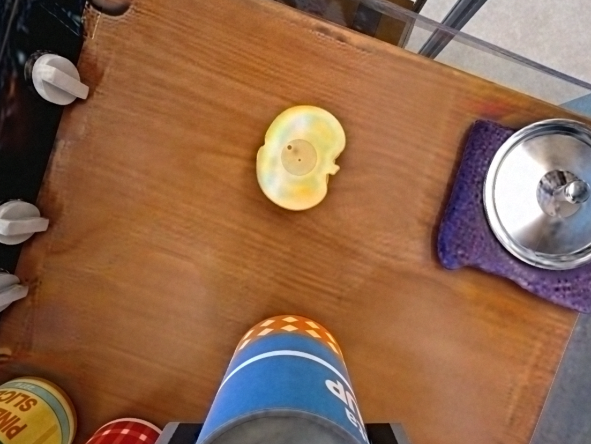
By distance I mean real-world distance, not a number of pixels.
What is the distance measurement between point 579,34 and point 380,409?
1.263m

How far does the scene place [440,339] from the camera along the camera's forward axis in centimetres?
20.1

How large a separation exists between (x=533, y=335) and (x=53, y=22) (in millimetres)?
373

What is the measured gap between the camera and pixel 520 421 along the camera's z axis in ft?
0.666

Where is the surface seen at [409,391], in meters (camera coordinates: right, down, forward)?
(0.082, 0.122, 0.202)

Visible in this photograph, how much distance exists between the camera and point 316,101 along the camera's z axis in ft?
0.639

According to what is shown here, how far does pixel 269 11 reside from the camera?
193mm

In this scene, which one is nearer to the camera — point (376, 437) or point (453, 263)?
point (376, 437)

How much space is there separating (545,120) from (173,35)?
9.94 inches

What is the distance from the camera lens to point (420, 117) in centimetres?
19.5

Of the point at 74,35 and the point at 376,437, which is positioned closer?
the point at 376,437

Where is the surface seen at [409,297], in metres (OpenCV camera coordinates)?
(0.081, 0.054, 0.200)

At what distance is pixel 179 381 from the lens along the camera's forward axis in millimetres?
203

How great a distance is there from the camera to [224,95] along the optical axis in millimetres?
195

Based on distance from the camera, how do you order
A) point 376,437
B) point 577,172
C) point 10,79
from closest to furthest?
point 376,437, point 10,79, point 577,172

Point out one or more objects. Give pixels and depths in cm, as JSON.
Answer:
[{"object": "purple cloth", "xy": [469, 249], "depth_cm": 18.6}, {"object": "stove knob", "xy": [6, 217], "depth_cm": 17.1}, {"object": "silver pot lid", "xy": [539, 202], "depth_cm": 18.1}]

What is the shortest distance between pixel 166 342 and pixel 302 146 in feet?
0.543

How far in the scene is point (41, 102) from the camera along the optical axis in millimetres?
178
